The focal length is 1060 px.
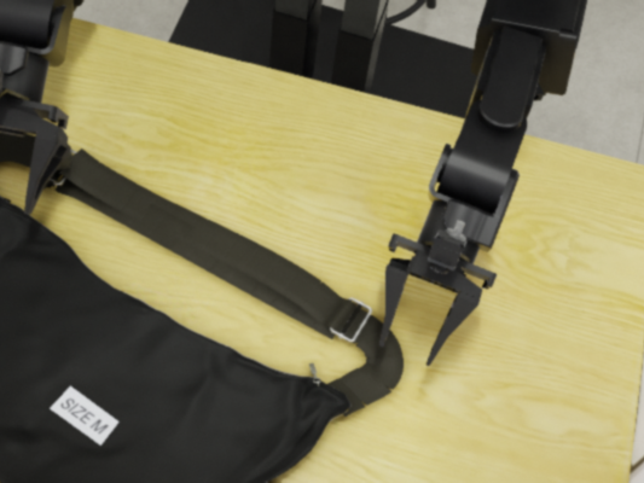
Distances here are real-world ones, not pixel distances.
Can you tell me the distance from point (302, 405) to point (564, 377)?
0.877ft

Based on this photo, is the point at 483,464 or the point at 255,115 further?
the point at 255,115

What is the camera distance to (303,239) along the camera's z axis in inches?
43.90

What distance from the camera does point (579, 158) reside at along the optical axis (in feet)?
3.925

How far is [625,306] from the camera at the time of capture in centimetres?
111.0

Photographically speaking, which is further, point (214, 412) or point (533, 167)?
point (533, 167)

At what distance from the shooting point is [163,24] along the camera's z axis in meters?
2.179

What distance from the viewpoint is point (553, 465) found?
1.019 metres

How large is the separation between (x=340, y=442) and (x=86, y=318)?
0.273 meters

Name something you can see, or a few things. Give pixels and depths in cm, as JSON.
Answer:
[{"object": "black bag strap", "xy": [134, 209], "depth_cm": 110.9}]

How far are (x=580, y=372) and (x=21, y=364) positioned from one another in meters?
0.548

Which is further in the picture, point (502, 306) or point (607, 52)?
point (607, 52)

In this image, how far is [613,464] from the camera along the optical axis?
3.362ft

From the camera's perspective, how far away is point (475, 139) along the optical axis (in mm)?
993

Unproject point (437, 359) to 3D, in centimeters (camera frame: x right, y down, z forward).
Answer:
(11.6, 11.8, 106.2)

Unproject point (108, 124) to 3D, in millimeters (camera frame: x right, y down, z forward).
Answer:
(-234, -128, 1163)

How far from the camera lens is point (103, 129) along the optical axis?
1160mm

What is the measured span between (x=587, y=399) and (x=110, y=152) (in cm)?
56.1
